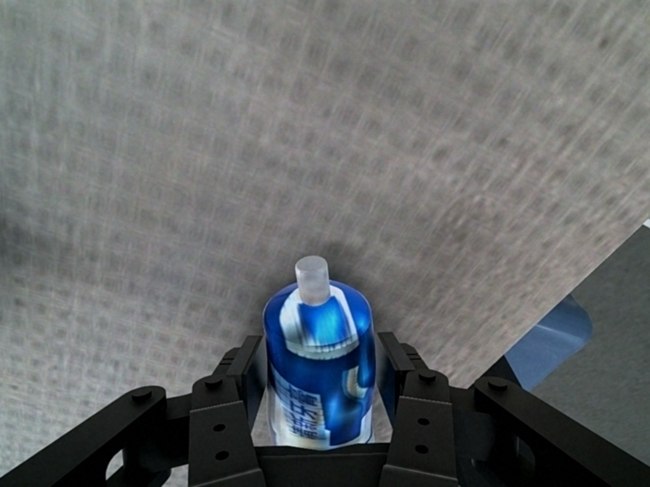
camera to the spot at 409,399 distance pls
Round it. 9 centimetres from the camera.
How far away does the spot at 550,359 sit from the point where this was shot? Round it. It's roughly 71 centimetres from the lens.
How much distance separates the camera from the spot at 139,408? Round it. Estimated at 9 centimetres.
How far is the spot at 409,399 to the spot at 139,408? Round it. Best guess: 7 centimetres.
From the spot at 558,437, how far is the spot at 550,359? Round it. My estimate is 76 centimetres.
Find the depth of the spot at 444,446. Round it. Estimated at 7 centimetres.
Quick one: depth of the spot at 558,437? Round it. Depth: 8 centimetres.
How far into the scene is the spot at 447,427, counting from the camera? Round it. It's roughly 8 centimetres from the lens.
